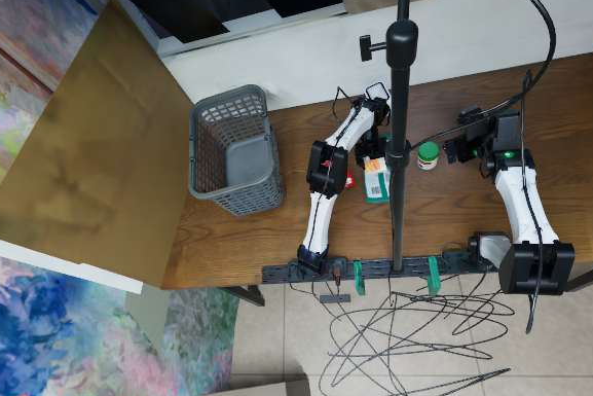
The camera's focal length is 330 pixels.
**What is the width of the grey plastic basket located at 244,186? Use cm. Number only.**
32.2

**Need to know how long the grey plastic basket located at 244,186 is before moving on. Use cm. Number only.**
46.8

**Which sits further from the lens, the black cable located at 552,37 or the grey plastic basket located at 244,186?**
grey plastic basket

